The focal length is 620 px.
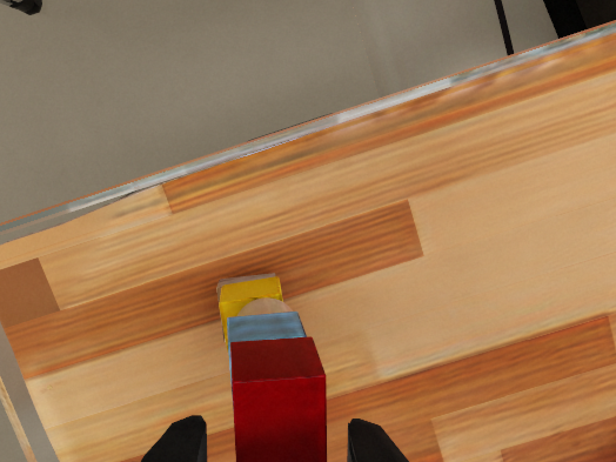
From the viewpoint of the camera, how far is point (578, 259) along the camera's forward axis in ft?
1.075

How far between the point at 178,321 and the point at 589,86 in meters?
0.239

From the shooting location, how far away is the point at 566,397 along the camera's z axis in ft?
1.125

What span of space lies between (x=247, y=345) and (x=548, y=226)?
7.31 inches

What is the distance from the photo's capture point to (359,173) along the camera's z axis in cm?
31.4

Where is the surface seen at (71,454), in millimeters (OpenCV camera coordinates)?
(-132, 124, 339)

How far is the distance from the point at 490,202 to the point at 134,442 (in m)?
0.231

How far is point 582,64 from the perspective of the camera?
12.14 inches

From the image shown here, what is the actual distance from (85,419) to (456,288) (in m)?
0.213

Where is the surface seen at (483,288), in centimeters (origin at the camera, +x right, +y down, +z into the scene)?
(9.2, 3.0, 32.9)

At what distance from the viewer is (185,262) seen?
1.050 ft

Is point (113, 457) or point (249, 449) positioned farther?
point (113, 457)

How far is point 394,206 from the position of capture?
31.8 cm

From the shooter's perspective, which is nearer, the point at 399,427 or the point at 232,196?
the point at 232,196

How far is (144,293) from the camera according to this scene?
0.322 m

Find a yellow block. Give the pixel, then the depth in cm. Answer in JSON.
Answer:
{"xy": [239, 290], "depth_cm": 29.2}

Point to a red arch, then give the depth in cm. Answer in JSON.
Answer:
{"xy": [278, 397], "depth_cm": 19.3}

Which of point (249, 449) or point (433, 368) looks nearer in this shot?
point (249, 449)

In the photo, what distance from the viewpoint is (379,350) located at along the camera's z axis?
13.13 inches
